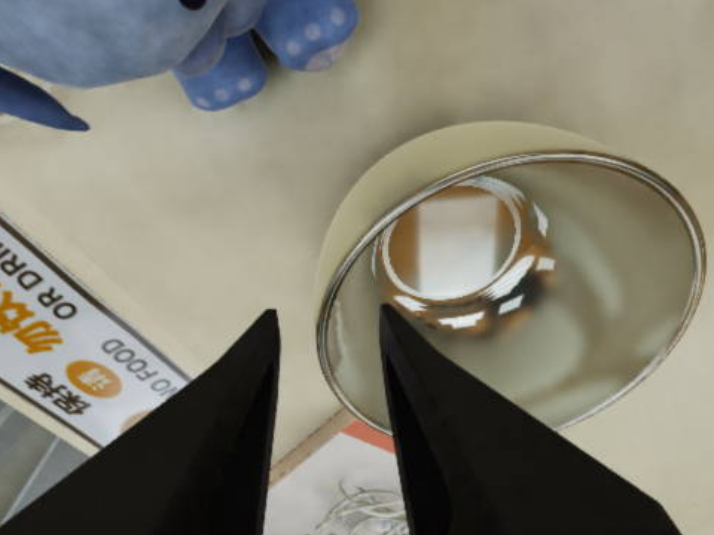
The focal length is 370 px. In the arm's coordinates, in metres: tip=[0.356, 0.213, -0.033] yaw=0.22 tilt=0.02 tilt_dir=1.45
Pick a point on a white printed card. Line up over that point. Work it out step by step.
White printed card: at (23, 326)
Where the gripper would land: (328, 308)
Error right in the image ≈ -0.147 m
Error up in the image ≈ -0.043 m
Image right, in the arm's axes = (cos(yaw), sin(yaw)) = (cos(0.22), sin(0.22)) = (0.976, 0.218)
Image up, in the arm's axes = (-sin(yaw), cos(yaw)) = (-0.218, 0.976)
Move = error right * image right + error up * image up = -0.147 * (0.976, 0.218) + (-0.043) * (-0.218, 0.976) = (-0.134, -0.074) m
New position = tip + move = (0.356, 0.213) + (-0.134, -0.074) = (0.222, 0.139) m
Length of the move = sqrt((-0.134)^2 + (-0.074)^2) = 0.153 m
Lined up to begin with (within 0.02 m)? 0.153 >= 0.02, so no
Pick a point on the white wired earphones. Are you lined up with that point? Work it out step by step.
White wired earphones: at (386, 525)
Where the gripper would land: (328, 308)
Error right in the image ≈ 0.029 m
Error up in the image ≈ -0.197 m
Image right, in the arm's axes = (cos(yaw), sin(yaw)) = (cos(0.22), sin(0.22)) = (0.976, 0.218)
Image up, in the arm's axes = (-sin(yaw), cos(yaw)) = (-0.218, 0.976)
Move = error right * image right + error up * image up = 0.029 * (0.976, 0.218) + (-0.197) * (-0.218, 0.976) = (0.071, -0.186) m
New position = tip + move = (0.356, 0.213) + (0.071, -0.186) = (0.427, 0.027) m
Length of the move = sqrt(0.071^2 + (-0.186)^2) = 0.199 m
Lined up (within 0.02 m)? 0.199 >= 0.02, so no
